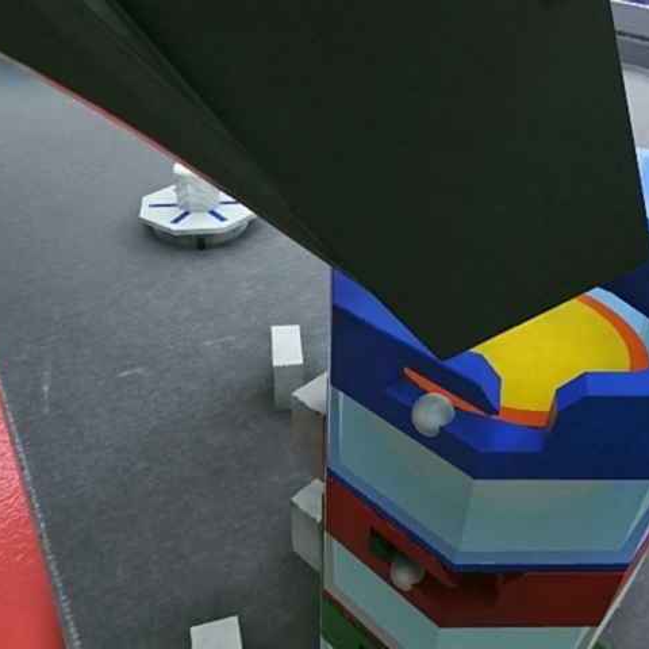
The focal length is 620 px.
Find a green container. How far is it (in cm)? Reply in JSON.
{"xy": [338, 633], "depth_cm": 15.1}
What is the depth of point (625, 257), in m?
0.054
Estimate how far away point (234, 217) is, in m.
0.408
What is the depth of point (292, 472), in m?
0.251
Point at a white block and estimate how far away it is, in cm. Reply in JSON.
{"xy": [287, 356], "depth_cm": 27.2}
